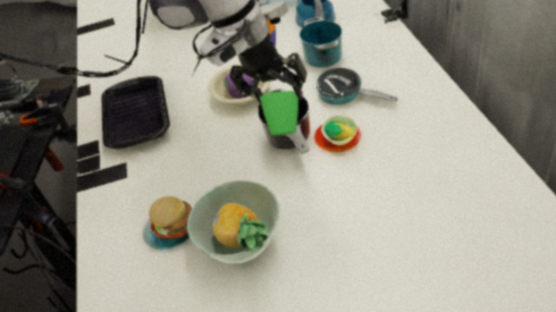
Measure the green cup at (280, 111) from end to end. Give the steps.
Physical size: about 8.6 cm
Opposite edges: (277, 92), (285, 134)
Size in the image = sqrt((285 - 277)^2 + (134 - 92)^2) = 43 px
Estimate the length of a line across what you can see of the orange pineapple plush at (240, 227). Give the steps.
Physical size: about 7.5 cm
Opposite edges: (231, 247), (250, 209)
Size in the image = sqrt((250 - 231)^2 + (247 - 209)^2) = 42 px
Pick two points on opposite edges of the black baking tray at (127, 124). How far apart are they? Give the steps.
Physical size: about 15.4 cm
Opposite edges: (102, 118), (166, 106)
Size in the image = sqrt((166 - 102)^2 + (118 - 106)^2) = 65 px
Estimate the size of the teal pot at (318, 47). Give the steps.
Physical size: about 14.2 cm
Opposite edges: (321, 18), (321, 68)
Size in the image = 68 - 18 = 50 px
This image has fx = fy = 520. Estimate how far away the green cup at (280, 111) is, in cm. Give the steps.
Depth = focal length * physical size / size in the image = 520 * 8.6 / 43 = 104.0 cm
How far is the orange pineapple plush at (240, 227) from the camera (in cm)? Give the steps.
Depth = focal length * physical size / size in the image = 520 * 7.5 / 42 = 92.9 cm
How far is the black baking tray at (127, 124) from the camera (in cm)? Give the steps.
Depth = focal length * physical size / size in the image = 520 * 15.4 / 65 = 123.2 cm
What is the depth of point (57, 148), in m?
2.358
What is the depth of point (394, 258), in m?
0.966
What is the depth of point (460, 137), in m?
1.181
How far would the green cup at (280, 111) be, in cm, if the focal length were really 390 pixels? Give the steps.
Depth = focal length * physical size / size in the image = 390 * 8.6 / 43 = 78.0 cm
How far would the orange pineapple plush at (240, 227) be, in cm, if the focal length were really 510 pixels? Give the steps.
Depth = focal length * physical size / size in the image = 510 * 7.5 / 42 = 91.1 cm
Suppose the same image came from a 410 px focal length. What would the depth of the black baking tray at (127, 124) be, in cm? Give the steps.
Depth = focal length * physical size / size in the image = 410 * 15.4 / 65 = 97.1 cm
